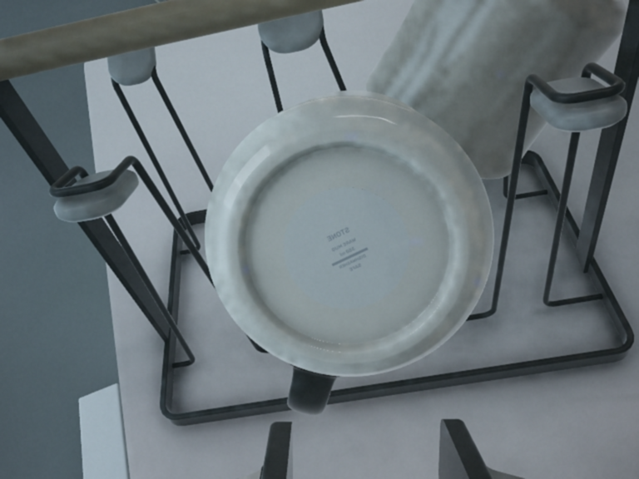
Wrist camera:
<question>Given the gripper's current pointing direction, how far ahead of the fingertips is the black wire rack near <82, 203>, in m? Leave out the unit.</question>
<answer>0.018</answer>
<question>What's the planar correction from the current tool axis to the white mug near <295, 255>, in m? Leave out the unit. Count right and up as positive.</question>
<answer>[-0.021, 0.057]</answer>
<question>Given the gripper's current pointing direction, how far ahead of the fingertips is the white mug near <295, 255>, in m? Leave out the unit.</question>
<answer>0.008</answer>
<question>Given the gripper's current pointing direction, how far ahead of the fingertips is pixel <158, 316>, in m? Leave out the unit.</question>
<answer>0.141</answer>
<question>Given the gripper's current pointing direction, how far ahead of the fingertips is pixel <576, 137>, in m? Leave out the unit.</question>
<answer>0.050</answer>
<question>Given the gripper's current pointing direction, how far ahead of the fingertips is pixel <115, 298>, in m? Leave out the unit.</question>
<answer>0.188</answer>
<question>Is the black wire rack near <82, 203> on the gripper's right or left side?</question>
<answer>left</answer>
